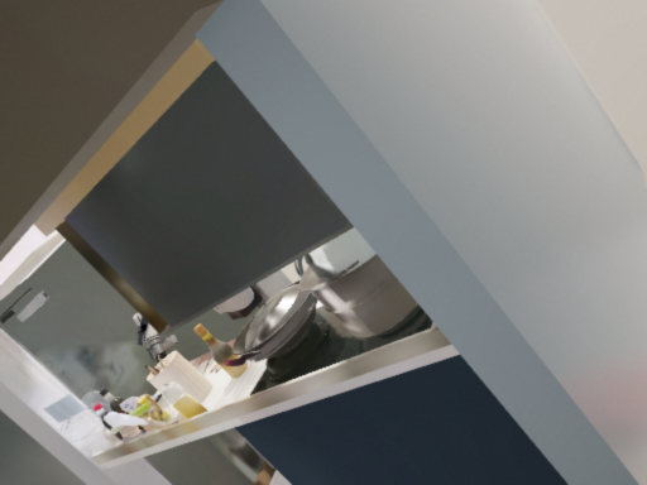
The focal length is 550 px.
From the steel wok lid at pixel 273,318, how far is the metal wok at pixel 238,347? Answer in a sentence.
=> The segment joining the steel wok lid at pixel 273,318 and the metal wok at pixel 238,347 has a length of 0.23 m.
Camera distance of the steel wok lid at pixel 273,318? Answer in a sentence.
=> The camera is separated from the steel wok lid at pixel 273,318 by 1.67 m.
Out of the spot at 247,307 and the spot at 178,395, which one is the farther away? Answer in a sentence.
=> As for the spot at 247,307 and the spot at 178,395, the farther away is the spot at 247,307.
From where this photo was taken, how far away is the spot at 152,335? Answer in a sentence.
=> Looking through the camera, the spot at 152,335 is about 2.40 m away.
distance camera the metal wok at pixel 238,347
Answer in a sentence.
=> The estimated depth of the metal wok at pixel 238,347 from the camera is 1.82 m.
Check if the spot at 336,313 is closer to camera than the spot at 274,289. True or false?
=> true
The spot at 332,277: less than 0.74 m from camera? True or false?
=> false
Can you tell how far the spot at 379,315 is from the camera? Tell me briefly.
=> The spot at 379,315 sits 1.42 m from the camera.
